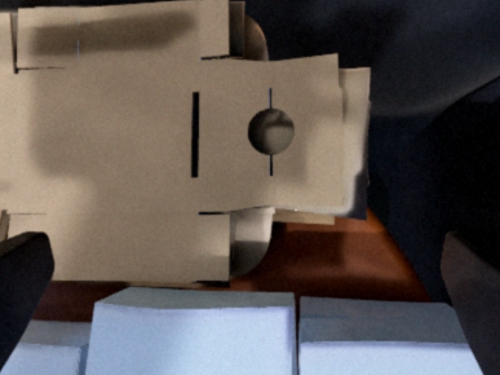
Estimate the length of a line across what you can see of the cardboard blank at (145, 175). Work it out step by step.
Actual span: about 13.3 cm
Endpoints: (145, 2), (145, 281)
Span in the image = 281 - 2 = 279 px
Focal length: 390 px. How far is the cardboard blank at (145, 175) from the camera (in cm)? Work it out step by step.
Depth = focal length * actual span / span in the image = 390 * 13.3 / 279 = 18.6 cm
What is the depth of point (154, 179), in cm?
18.2
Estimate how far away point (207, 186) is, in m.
0.18
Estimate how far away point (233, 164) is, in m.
0.18
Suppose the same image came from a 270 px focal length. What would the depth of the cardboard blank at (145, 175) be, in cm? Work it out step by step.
Depth = focal length * actual span / span in the image = 270 * 13.3 / 279 = 12.9 cm
